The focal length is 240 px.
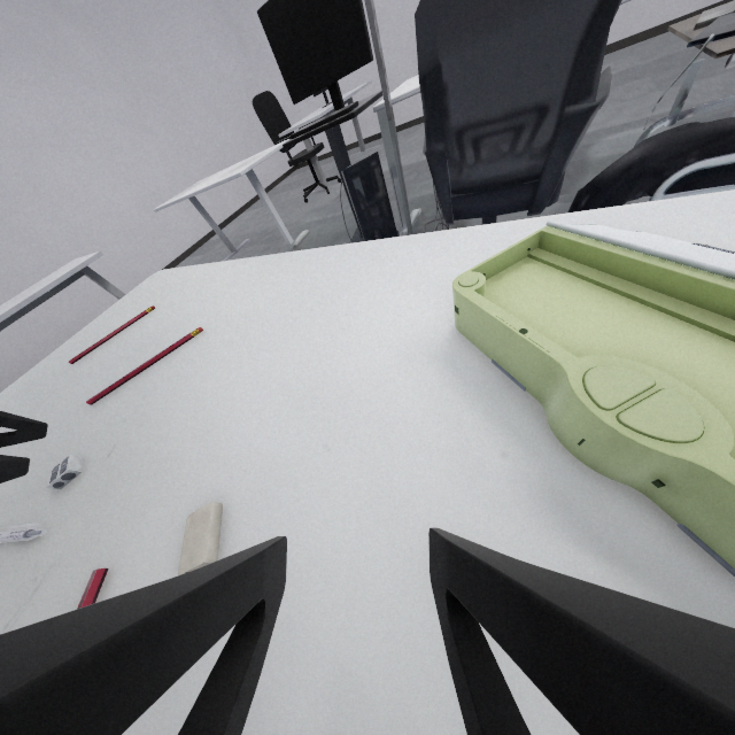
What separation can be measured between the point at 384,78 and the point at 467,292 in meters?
1.51

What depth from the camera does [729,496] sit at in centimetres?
7.9

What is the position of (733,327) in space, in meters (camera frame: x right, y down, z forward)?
(0.176, -0.019, 0.113)

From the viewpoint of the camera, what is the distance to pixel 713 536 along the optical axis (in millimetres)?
91

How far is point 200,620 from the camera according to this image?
1.39 inches

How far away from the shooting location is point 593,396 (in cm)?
10.3

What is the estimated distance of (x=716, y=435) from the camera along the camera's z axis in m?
0.08

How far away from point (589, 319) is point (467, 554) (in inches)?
6.52

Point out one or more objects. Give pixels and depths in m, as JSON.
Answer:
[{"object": "silver pencil sharpener", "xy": [66, 469], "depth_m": 0.258}, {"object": "red pencil", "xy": [175, 345], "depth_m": 0.367}, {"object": "pen", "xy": [20, 532], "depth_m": 0.226}]

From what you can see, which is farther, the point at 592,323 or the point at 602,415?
the point at 592,323

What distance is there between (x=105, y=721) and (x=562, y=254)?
10.13 inches

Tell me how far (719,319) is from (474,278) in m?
0.12

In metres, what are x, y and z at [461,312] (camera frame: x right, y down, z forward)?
(0.072, -0.042, 0.182)

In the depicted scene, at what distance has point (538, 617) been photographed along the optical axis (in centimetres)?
2.7

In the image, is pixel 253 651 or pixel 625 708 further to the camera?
pixel 253 651

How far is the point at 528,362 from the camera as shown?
13.8 centimetres

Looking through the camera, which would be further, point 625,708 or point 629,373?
point 629,373

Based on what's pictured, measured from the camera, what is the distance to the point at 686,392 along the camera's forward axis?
0.09m
